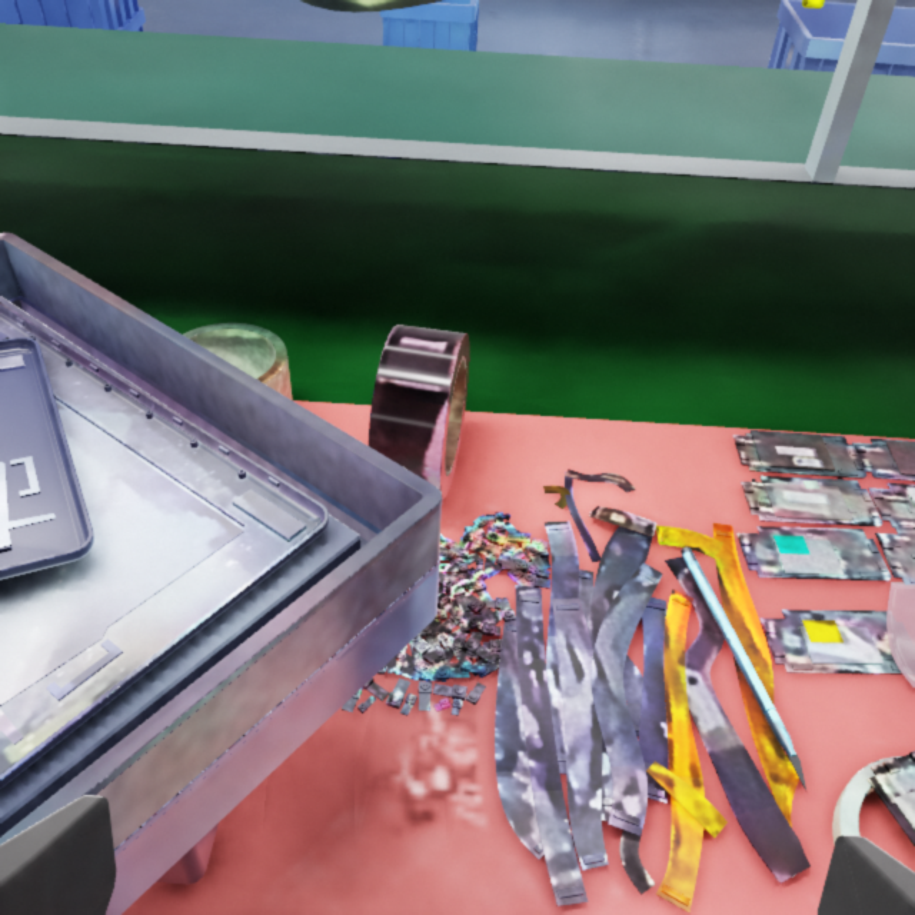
(1) Which horizontal and vertical shift centers the end effector on the dark tray near (133, 871), in cm? Number only. Count left and up as positive.
Solution: 10.7, -13.2
(2) Along the approach direction, how far is the orange strip near (679, 779) past the fingertips, in cm? Number only.
Solution: 28.2
(3) If the end effector travels 27 cm straight along where it's pointed, does it stop short of the dark tray near (133, 871)?
Solution: no
(4) How far is the orange strip near (679, 779) displaced sideways from the gripper fingers, in cm? Number only. Positive means left.
Solution: -10.5
(5) What's the sideways correction so the jaws line up with the grey strip near (582, 819), in cm? Number only. Count left as positive.
Solution: -5.3
